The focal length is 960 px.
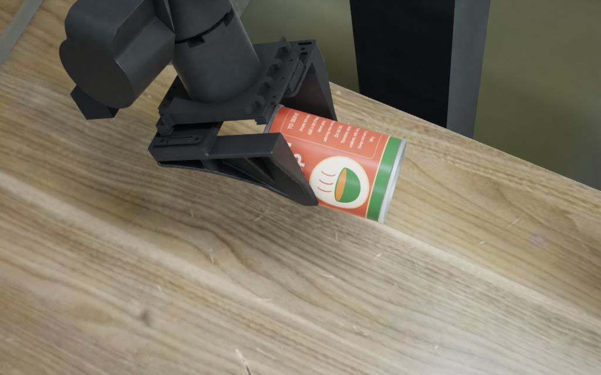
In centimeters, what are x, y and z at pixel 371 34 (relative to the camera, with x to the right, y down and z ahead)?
(9.3, -20.1, 126.2)

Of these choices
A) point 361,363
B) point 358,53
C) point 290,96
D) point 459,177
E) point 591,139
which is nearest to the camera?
point 290,96

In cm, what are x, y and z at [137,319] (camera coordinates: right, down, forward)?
(-14.2, 11.4, 83.1)

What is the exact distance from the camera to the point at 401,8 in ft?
3.835

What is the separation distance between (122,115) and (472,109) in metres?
0.795

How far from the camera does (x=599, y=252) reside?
0.810 meters

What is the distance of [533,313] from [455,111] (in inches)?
25.72

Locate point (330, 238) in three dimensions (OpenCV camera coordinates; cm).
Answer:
(2.6, 4.5, 84.1)

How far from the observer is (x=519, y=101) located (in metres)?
1.835

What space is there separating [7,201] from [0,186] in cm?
1.8

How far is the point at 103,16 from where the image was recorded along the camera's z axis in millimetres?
571

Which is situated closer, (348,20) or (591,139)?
(591,139)

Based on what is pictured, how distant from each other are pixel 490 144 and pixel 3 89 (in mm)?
1083

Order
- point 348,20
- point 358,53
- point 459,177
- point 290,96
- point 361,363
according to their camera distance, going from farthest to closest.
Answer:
point 348,20
point 358,53
point 459,177
point 361,363
point 290,96

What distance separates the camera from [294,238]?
0.845m

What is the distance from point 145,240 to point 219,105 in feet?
0.749

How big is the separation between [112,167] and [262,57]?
0.254 meters

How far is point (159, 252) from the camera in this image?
854 mm

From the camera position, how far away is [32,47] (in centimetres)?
95.5

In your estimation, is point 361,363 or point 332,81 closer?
point 361,363

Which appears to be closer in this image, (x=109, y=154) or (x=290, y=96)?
(x=290, y=96)

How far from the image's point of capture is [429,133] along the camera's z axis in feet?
2.854

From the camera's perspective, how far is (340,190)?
705mm
